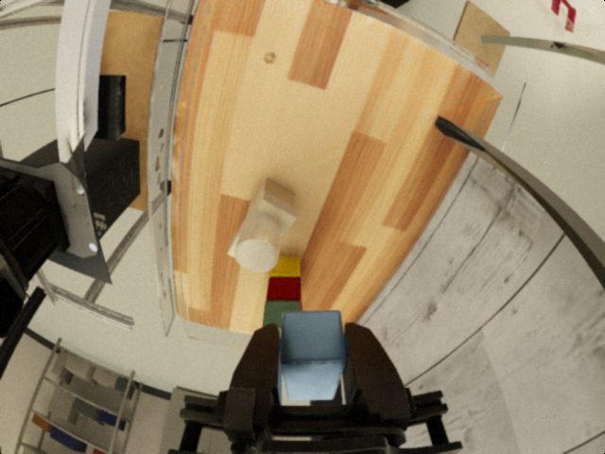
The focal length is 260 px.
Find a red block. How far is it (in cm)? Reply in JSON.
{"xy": [292, 287], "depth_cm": 22.6}
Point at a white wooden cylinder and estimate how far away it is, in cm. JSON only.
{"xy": [248, 253], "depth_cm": 15.8}
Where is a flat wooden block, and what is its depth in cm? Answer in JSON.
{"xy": [282, 214], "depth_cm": 17.8}
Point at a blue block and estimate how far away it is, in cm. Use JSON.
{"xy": [325, 359], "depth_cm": 9.9}
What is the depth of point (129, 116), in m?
0.497
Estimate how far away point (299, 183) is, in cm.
21.4
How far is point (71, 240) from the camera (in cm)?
21.6
